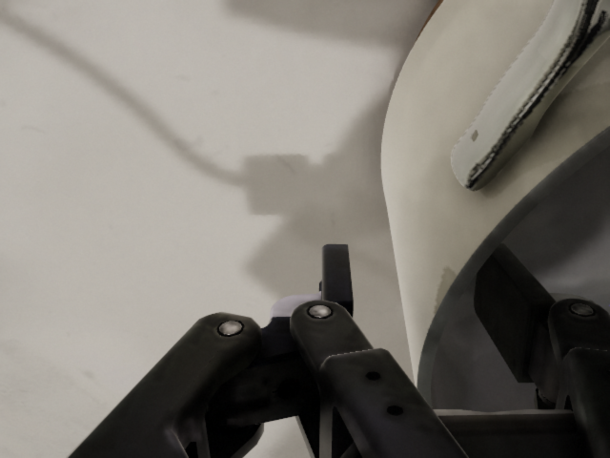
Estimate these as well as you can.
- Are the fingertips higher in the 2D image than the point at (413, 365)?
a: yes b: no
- a
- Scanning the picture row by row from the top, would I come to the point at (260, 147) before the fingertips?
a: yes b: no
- a
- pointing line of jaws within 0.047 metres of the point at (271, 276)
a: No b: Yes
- a
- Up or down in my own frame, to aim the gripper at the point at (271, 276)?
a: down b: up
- a
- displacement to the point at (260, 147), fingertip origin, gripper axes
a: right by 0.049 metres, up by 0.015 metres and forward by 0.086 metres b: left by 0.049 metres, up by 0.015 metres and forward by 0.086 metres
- b
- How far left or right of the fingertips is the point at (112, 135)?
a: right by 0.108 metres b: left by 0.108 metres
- b
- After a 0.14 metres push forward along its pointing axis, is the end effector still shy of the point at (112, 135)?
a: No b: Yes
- a
